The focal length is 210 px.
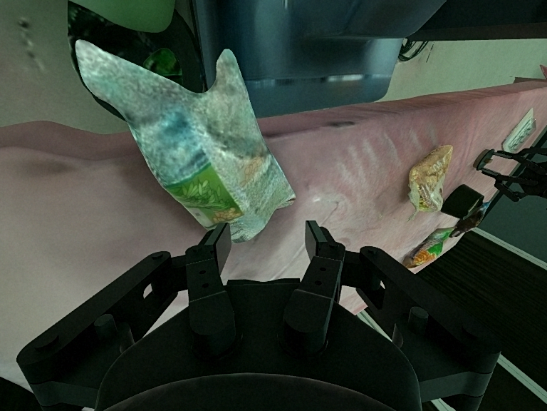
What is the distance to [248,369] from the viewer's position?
5.4 centimetres

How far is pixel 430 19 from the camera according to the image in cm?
51.3

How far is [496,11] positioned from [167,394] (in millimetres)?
738

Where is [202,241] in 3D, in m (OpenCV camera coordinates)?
(-0.045, 0.023, 0.132)

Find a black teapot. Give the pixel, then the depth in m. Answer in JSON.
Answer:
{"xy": [458, 205], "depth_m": 0.577}

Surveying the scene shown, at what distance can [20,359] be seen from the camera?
0.186 ft

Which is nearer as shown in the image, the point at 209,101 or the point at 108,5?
the point at 209,101

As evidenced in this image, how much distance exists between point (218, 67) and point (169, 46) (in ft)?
2.472

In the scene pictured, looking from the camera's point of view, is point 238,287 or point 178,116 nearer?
point 238,287

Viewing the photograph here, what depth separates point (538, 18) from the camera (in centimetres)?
38.0

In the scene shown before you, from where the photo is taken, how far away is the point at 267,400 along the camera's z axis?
0.025 m

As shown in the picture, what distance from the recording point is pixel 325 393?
27mm

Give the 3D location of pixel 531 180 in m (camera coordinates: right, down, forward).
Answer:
(0.591, -0.058, 0.478)

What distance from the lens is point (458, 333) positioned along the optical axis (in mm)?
61

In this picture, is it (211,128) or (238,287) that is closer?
(238,287)

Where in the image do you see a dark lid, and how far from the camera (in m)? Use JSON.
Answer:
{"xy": [477, 165], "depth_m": 0.551}

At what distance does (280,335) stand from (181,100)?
0.493 feet

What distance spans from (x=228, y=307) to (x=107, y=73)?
5.79 inches

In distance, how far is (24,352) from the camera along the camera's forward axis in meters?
0.059
